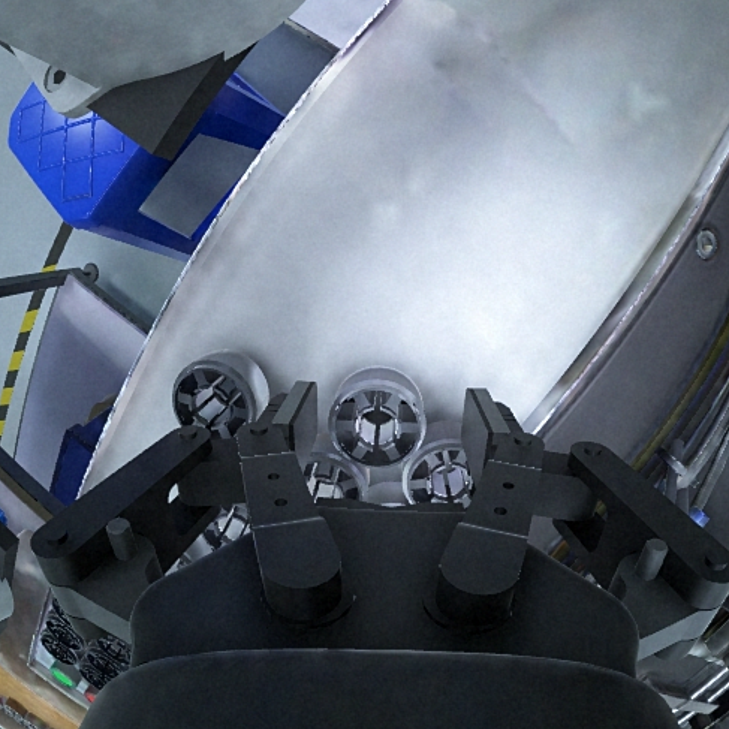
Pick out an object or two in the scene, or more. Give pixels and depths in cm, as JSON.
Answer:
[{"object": "grey stator core", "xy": [342, 427], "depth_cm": 16.0}]

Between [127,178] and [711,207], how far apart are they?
0.643 m

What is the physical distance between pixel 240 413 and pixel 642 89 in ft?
0.704

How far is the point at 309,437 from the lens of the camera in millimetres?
145

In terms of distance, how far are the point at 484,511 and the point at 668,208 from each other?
159 mm

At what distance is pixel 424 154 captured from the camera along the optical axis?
152 mm

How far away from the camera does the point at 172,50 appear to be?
121 mm

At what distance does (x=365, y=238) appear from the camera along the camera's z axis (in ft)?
0.531

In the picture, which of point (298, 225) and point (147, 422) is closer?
point (298, 225)

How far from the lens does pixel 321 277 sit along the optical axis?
167 mm

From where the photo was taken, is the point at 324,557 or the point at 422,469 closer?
the point at 324,557

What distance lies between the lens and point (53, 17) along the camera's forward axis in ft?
0.264

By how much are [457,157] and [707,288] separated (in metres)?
0.118

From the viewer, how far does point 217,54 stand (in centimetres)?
13.1

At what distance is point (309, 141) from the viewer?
0.501 feet

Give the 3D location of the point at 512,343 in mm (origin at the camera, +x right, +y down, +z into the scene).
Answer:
(59, -8, 169)

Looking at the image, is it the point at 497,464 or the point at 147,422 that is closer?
the point at 497,464

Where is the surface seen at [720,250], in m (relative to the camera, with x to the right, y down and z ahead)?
(0.148, -0.045, 0.137)
